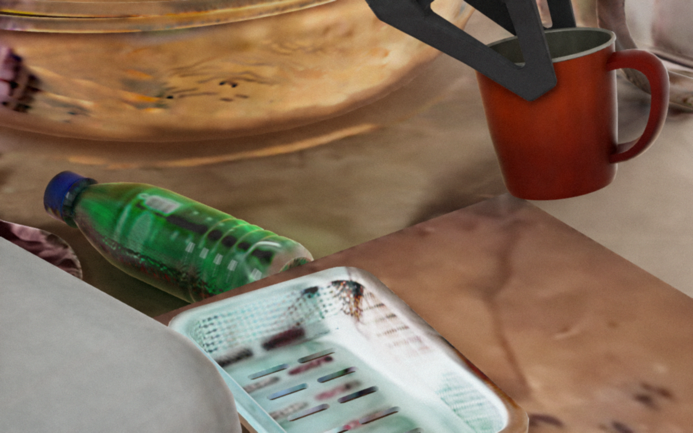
- Checking: how far is the green plastic bottle at column 110, row 217 from my camera right now?
- It's about 787 millimeters away.
- Length of the straight line joining the green plastic bottle at column 110, row 217 and the cup at column 583, row 103?
- I'd say 298 millimeters.
- Tell me how far into the scene the cup at column 583, row 103 sits, measured from the camera.
- It's 607 millimeters away.
- What's the distance from my viewpoint to the point at column 685, row 372?
- The camera is 612 millimeters from the point at column 685, row 372.
- what depth is the point at column 673, row 77 at
- Roughly 1053 millimeters from the viewpoint.
- please estimate depth for the point at column 345, row 67
- It's roughly 923 millimeters from the lens.
- Which object, the point at column 81, row 20 or the point at column 380, row 363, has more distance to the camera?
- The point at column 81, row 20 is farther.
